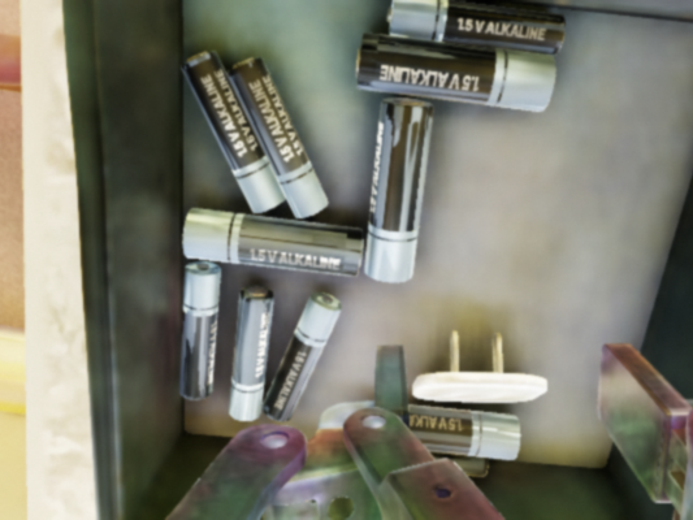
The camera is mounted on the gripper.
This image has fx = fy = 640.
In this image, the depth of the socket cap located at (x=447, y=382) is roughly 17.7cm.
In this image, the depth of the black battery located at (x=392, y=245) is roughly 17.6cm.
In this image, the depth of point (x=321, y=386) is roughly 21.0cm.
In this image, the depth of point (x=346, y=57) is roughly 17.2cm.
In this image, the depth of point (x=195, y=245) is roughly 17.8cm.
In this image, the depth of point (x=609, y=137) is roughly 17.7cm.
